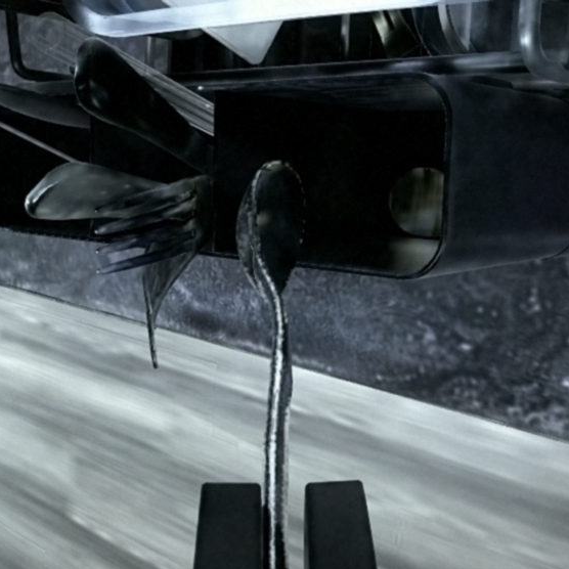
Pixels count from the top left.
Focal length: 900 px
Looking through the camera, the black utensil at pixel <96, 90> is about 22.1 cm away.
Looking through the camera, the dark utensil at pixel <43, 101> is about 34.8 cm away.
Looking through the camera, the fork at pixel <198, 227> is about 29.3 cm away.
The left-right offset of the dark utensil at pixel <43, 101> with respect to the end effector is 9.0 cm left.
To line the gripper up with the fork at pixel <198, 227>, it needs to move 2.6 cm left.
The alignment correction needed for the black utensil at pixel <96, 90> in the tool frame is 4.5 cm left and 3.9 cm up.
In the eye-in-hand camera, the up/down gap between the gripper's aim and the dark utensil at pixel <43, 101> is 1.6 cm up.
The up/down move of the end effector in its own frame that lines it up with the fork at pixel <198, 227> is 1.3 cm down.
